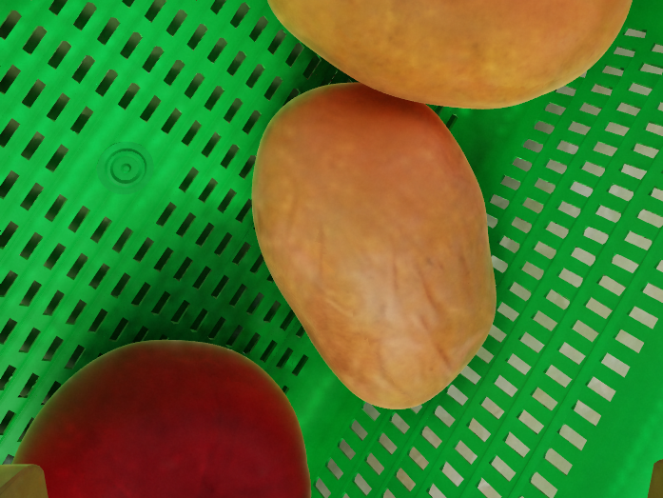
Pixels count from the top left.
the wrinkled orange oval produce near (394, 198) height off gripper centerline, wrist view	up 4 mm
remaining TCP advance to the wrinkled orange oval produce near (394, 198)	88 mm
claw alignment to the point at (256, 12)	left 27 mm and up 42 mm
the wrinkled orange oval produce near (394, 198) sideways correction	right 10 mm
jaw tips to the point at (256, 12) forward along the approach axis	132 mm
